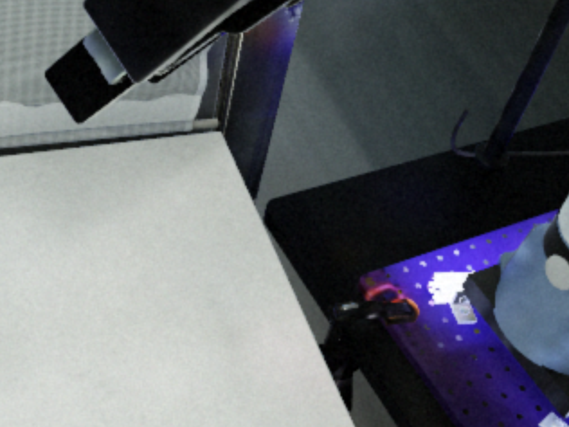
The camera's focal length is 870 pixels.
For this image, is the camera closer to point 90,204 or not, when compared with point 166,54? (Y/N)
N

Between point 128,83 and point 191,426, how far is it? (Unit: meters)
about 0.565 metres

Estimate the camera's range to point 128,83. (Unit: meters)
about 0.259 metres

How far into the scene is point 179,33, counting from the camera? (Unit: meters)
about 0.207 metres

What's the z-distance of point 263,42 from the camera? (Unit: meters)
about 0.982 metres

